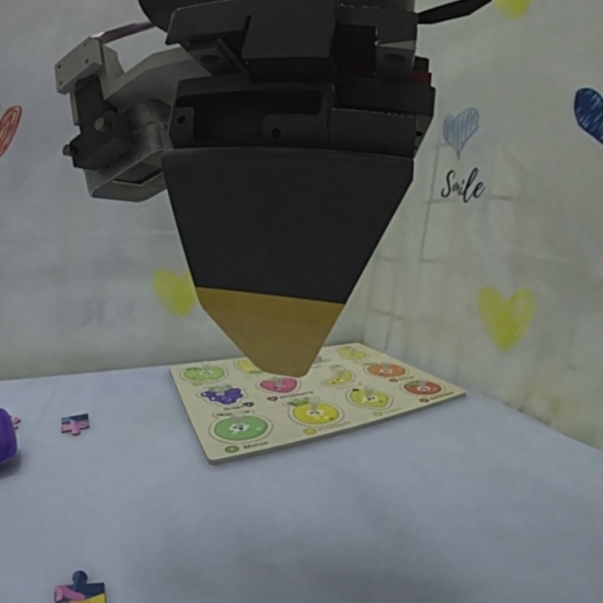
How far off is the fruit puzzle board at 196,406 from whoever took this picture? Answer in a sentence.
The camera is 34.7 cm from the fruit puzzle board at 196,406.

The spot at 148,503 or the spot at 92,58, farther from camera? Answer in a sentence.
The spot at 148,503 is the farther one.

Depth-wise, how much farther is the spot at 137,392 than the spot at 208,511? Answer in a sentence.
The spot at 137,392 sits 17.9 cm further back.

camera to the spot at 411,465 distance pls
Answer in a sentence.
I'd estimate 25.8 cm.

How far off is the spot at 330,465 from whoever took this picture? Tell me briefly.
26.3 cm from the camera.

